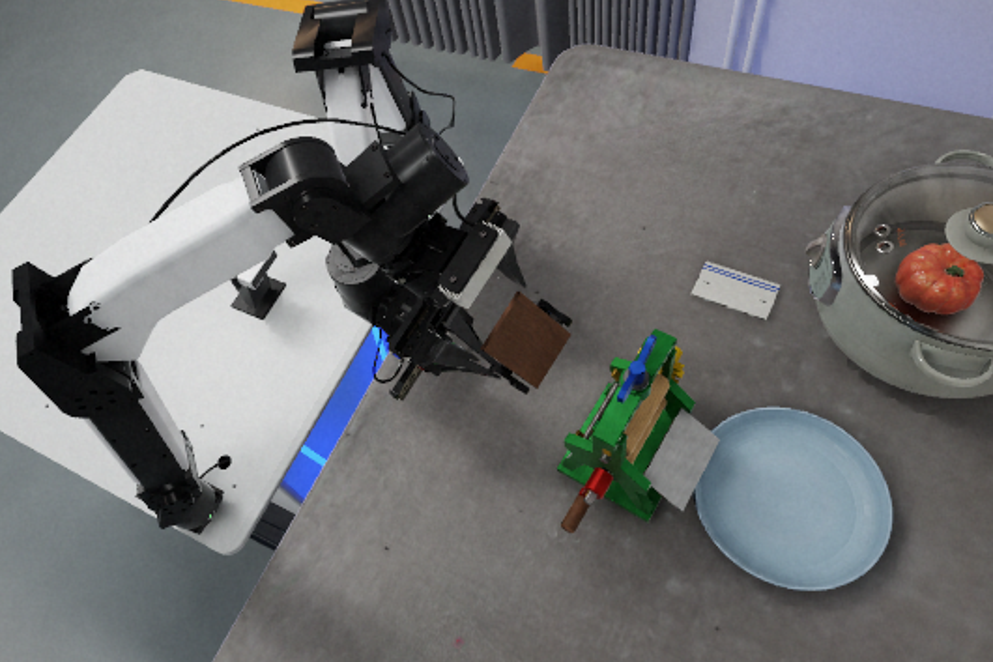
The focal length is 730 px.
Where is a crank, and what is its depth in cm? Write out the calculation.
Pixel: (599, 479)
Edges: (566, 532), (606, 471)
Apparent span = sqrt((606 - 566)**2 + (532 - 471)**2) = 73 px
Physical span ~ 8.2 cm
Depth = focal length * physical span / apparent span = 730 * 8.2 / 73 = 82.0 cm
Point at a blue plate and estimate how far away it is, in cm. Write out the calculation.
Pixel: (805, 498)
Edges: (768, 582), (823, 419)
Apparent span = sqrt((823 - 768)**2 + (582 - 419)**2) = 172 px
Physical span ~ 19.2 cm
Depth = focal length * physical span / apparent span = 730 * 19.2 / 172 = 81.5 cm
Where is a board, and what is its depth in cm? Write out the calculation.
Pixel: (532, 328)
Edges: (503, 377), (549, 304)
Apparent span = sqrt((549 - 503)**2 + (377 - 304)**2) = 86 px
Physical span ~ 8.8 cm
Depth = focal length * physical span / apparent span = 730 * 8.8 / 86 = 74.7 cm
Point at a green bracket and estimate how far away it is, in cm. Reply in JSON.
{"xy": [604, 427], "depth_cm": 69.2}
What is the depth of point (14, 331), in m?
1.119
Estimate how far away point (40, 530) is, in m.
1.801
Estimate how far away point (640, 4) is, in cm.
190.2
